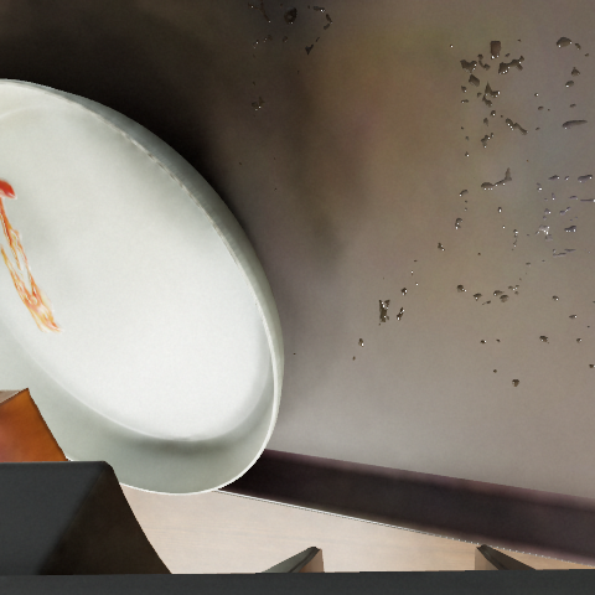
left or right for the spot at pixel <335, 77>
Left, I think.
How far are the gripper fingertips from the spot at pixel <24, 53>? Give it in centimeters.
21.8 centimeters, roughly.
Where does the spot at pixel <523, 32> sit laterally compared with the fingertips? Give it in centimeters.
Roughly 3.2 centimeters to the right.
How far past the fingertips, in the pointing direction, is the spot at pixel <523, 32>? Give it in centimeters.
Estimated 8.0 centimeters.
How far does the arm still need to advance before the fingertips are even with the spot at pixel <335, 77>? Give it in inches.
Roughly 4.0 inches ahead of the tips.
